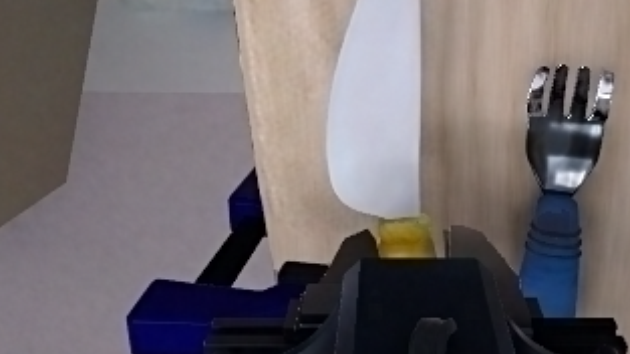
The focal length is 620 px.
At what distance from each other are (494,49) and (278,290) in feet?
0.388

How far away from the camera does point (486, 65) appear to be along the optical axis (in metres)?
0.199

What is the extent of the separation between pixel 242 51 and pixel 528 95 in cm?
10.0

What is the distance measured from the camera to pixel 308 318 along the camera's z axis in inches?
5.77

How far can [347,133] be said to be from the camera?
172mm

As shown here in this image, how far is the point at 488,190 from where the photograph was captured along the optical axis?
0.218 m

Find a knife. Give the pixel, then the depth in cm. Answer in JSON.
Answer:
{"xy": [381, 23], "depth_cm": 15.7}

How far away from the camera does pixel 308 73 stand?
21.6 centimetres

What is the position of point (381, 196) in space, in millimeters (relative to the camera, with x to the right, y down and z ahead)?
(20, 5, 179)

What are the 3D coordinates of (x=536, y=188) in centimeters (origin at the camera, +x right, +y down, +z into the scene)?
(7.9, 0.4, 21.3)

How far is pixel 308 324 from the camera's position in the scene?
0.146m

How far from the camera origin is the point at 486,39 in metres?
0.196

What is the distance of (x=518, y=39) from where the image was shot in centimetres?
19.3

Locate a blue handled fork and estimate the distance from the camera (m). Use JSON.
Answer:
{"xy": [552, 266], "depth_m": 0.204}

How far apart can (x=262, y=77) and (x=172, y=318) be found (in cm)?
8.9
